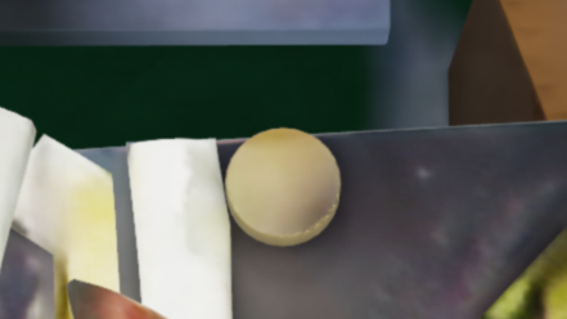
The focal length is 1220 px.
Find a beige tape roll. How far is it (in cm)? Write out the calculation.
Location: (264, 194)
Endpoints: (282, 128), (282, 245)
Span in the image = 245 − 128 = 117 px
Actual span ≈ 6.1 cm
Distance from the camera = focal length × actual span ÷ span in the image = 1220 × 6.1 ÷ 117 = 63.6 cm
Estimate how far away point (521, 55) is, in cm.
86.0
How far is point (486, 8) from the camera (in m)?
1.15
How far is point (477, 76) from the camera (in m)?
1.20
